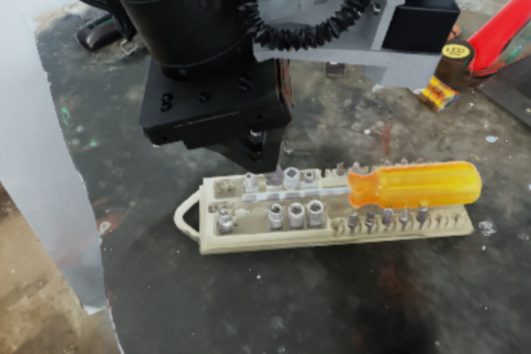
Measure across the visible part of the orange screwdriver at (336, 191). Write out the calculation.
True span ≈ 16.5 cm
Opposite edges: (243, 198), (480, 181)
Span in the image = √((480 - 243)² + (198 - 181)²) = 238 px
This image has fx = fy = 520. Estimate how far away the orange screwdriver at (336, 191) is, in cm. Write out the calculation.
Distance = focal length · true span / span in the image = 520 · 16.5 / 238 = 36.1 cm
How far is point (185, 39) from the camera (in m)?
0.227
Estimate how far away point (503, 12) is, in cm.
48.9
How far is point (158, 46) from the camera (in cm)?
23.6
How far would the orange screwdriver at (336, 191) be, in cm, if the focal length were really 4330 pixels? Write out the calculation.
Distance = focal length · true span / span in the image = 4330 · 16.5 / 238 = 300.2 cm
